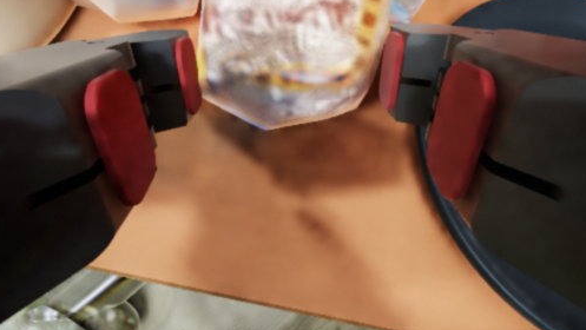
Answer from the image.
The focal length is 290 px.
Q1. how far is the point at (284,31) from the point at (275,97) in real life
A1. 31 millimetres

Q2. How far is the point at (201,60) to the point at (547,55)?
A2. 138 millimetres

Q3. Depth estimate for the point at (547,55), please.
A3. 62 millimetres

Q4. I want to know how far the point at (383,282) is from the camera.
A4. 171 millimetres

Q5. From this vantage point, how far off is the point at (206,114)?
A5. 193 millimetres

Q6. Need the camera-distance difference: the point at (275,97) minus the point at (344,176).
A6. -40 millimetres

